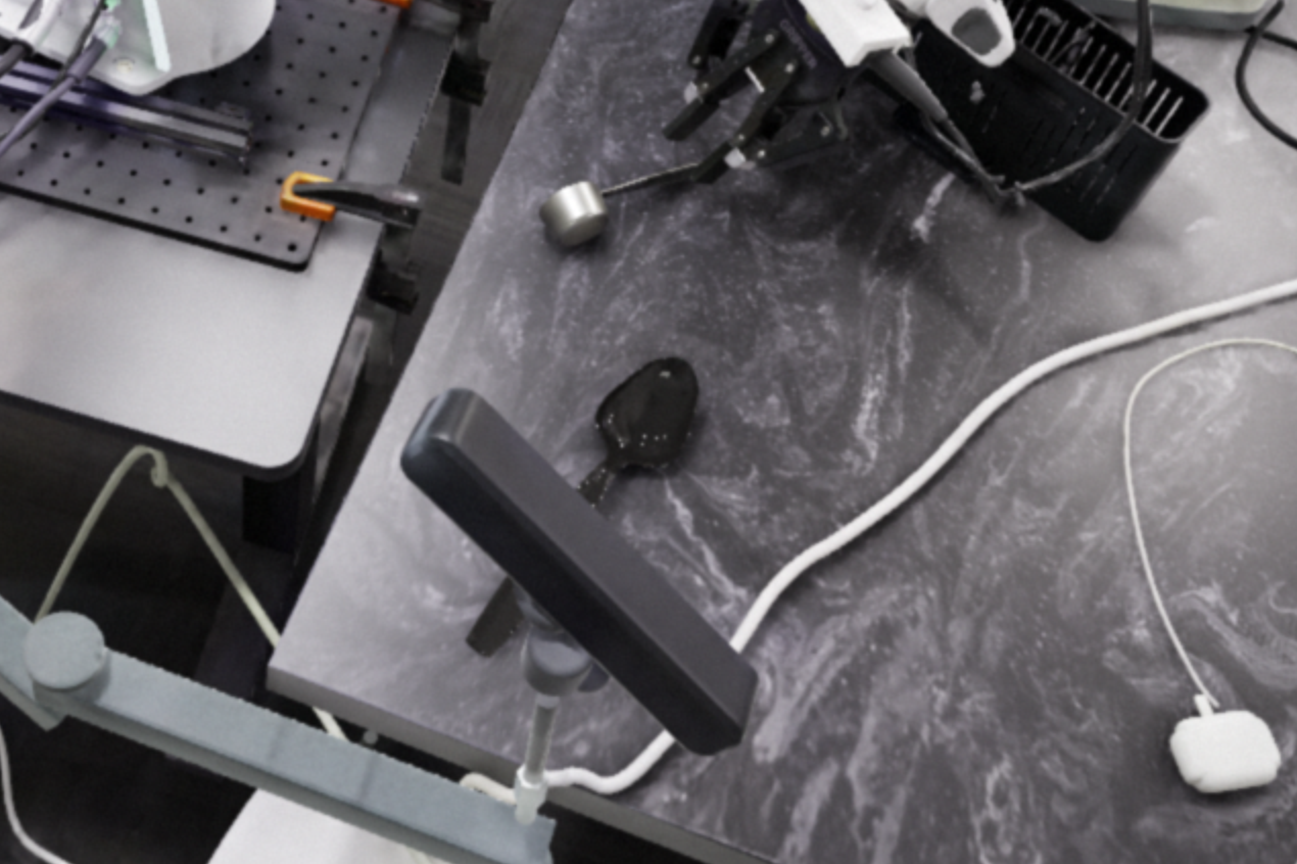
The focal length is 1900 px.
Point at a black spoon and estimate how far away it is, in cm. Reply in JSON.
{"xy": [664, 411], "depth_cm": 118.5}
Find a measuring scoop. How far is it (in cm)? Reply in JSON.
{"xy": [579, 217], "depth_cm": 122.6}
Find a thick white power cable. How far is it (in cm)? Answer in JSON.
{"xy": [1175, 321], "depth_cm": 125.3}
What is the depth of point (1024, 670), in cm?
112.5
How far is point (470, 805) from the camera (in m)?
0.86
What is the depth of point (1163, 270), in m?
1.29
